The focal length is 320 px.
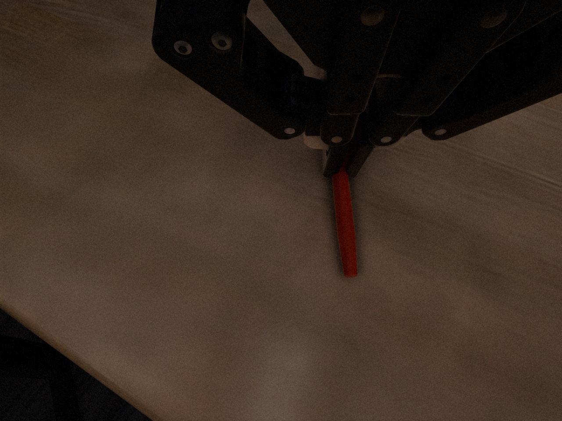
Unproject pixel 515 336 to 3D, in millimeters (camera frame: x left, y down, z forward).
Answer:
(-95, 51, 131)

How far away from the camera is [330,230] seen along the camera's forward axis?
0.153 metres

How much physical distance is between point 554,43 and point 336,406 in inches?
5.19

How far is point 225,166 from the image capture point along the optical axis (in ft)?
0.556

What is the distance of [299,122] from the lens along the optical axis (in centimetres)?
11.3

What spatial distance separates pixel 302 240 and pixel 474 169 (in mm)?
100

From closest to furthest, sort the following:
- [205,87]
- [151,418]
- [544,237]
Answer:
1. [205,87]
2. [151,418]
3. [544,237]

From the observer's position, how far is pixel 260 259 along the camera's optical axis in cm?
14.6

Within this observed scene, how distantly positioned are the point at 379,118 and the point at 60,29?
234mm

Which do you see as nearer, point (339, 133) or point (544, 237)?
point (339, 133)

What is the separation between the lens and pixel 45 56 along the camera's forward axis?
0.209m

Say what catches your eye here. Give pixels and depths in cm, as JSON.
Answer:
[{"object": "red pen", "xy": [347, 220], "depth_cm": 14.6}]

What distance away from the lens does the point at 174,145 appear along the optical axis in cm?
17.6

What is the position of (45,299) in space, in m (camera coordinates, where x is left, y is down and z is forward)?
(0.099, 0.038, 0.137)

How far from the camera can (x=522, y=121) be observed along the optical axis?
18.6cm

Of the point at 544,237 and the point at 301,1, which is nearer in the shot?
the point at 301,1

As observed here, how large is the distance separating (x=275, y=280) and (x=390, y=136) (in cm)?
7.5

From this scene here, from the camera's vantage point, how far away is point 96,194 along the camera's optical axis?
0.161 metres
